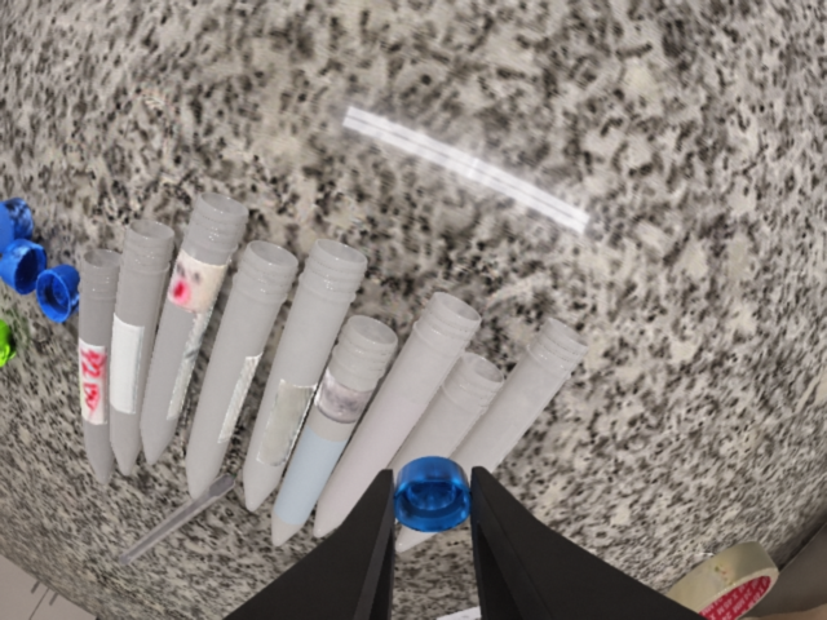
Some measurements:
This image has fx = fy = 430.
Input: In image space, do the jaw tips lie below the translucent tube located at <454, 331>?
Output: Yes
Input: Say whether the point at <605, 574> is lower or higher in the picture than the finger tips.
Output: Lower
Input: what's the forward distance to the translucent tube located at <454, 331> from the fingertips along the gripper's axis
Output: About 28 mm
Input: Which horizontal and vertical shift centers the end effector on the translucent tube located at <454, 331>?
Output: Right: 7 mm; up: 32 mm
